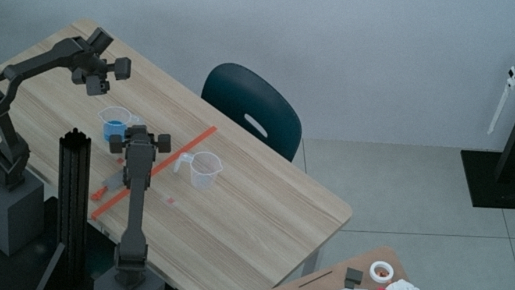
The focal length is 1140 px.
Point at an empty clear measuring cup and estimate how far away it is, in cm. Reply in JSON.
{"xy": [209, 163], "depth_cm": 350.9}
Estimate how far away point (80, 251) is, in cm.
333.9
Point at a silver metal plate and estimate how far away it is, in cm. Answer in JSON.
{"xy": [113, 181], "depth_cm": 345.3}
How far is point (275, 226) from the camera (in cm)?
343.6
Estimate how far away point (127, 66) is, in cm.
331.8
